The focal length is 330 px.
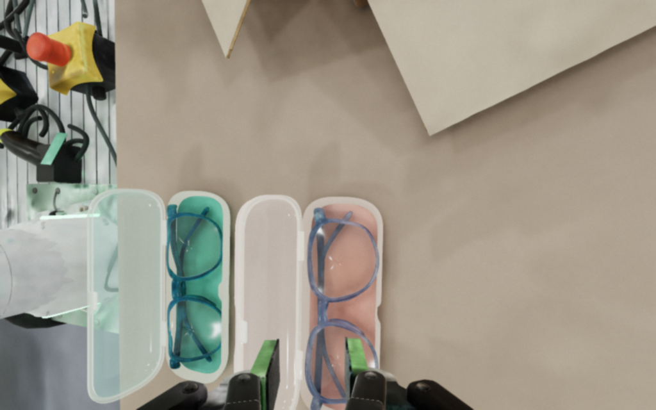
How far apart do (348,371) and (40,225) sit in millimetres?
504

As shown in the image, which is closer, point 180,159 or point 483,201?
point 483,201

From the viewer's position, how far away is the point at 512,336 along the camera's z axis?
0.711ft

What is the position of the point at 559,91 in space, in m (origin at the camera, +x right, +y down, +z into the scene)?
(0.144, -0.071, 0.205)

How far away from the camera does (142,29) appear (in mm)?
320

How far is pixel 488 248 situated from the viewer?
8.69 inches

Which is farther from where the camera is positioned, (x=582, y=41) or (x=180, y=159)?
(x=180, y=159)

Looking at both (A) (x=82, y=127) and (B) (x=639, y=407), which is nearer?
(B) (x=639, y=407)

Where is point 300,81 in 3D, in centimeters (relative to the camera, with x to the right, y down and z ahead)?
(-2.2, -9.9, 26.5)

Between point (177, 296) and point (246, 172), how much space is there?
4.69 inches

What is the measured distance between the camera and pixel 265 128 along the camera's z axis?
27.6 cm

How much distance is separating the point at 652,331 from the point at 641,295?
22 millimetres

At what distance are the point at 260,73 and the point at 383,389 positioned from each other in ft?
0.82

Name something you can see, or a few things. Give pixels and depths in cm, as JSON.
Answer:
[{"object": "green glasses case", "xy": [119, 366], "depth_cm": 27.6}]

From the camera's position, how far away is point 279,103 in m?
0.27

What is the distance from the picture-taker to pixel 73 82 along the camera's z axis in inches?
19.22

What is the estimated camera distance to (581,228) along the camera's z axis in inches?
7.98

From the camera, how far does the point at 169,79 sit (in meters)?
0.31
